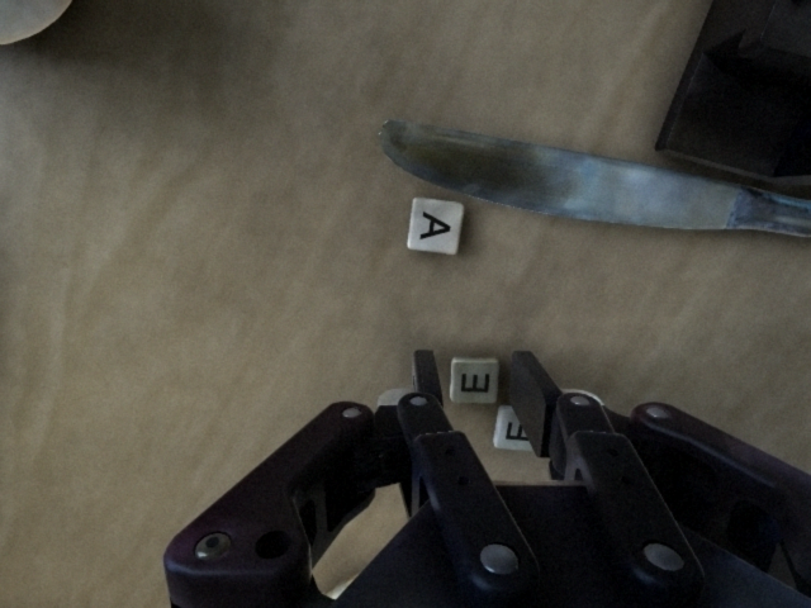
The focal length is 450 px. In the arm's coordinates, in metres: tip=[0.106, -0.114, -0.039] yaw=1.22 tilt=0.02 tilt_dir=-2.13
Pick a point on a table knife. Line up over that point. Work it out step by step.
Table knife: pixel (570, 189)
Going straight down, the gripper lands at: (468, 365)
Offset right in the image ≈ 0.033 m
Offset up in the image ≈ 0.067 m
Image right, in the arm's axes = (cos(yaw), sin(yaw)) = (cos(1.22), sin(1.22)) = (0.344, 0.939)
Image up, in the arm's axes = (-sin(yaw), cos(yaw)) = (-0.939, 0.344)
Move = offset right × image right + offset up × image up = 0.033 × (0.344, 0.939) + 0.067 × (-0.939, 0.344) = (-0.052, 0.054) m
New position = tip + move = (0.106, -0.114) + (-0.052, 0.054) = (0.054, -0.060) m
Length of the move = √((-0.052)² + 0.054²) = 0.075 m
Lined up to begin with (within 0.02 m)? 0.075 ≥ 0.02, so no
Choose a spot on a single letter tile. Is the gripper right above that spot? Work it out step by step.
Single letter tile: pixel (441, 217)
Going straight down, the gripper lands at: (468, 365)
Offset right in the image ≈ -0.012 m
Offset up in the image ≈ 0.057 m
Image right, in the arm's axes = (cos(yaw), sin(yaw)) = (cos(1.22), sin(1.22)) = (0.344, 0.939)
Image up, in the arm's axes = (-sin(yaw), cos(yaw)) = (-0.939, 0.344)
Move = offset right × image right + offset up × image up = -0.012 × (0.344, 0.939) + 0.057 × (-0.939, 0.344) = (-0.058, 0.008) m
New position = tip + move = (0.106, -0.114) + (-0.058, 0.008) = (0.048, -0.106) m
Length of the move = √((-0.058)² + 0.008²) = 0.059 m
Lined up (within 0.02 m)? 0.059 ≥ 0.02, so no
